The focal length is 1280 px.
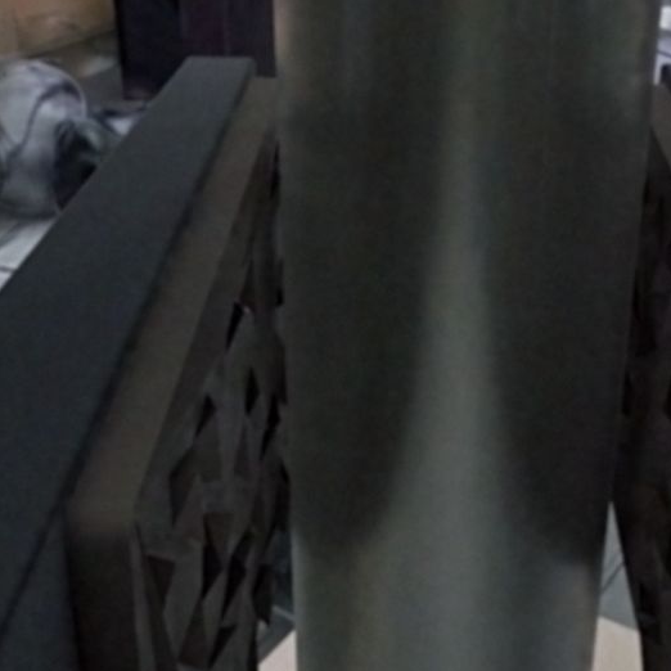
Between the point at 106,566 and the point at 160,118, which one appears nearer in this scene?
the point at 106,566

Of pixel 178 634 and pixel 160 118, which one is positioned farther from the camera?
pixel 160 118

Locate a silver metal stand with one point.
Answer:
[423, 343]

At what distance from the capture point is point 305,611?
2.94 inches

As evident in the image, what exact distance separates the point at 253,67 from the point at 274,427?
0.023 meters

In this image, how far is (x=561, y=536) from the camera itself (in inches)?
2.65

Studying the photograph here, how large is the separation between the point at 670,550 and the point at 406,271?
0.018m

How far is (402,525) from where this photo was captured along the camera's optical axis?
0.066m

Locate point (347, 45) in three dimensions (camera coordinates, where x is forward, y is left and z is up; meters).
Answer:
(0.055, -0.001, 0.013)

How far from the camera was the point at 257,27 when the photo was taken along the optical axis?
1219 millimetres

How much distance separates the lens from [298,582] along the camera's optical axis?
0.246 ft

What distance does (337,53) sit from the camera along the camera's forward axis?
5.6 centimetres

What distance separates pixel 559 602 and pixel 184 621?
0.030 metres

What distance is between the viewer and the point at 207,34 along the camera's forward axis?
1226 millimetres

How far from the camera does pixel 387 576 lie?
0.068 meters

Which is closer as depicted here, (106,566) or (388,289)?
(106,566)

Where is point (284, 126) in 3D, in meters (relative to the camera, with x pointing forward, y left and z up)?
(0.061, 0.002, 0.010)
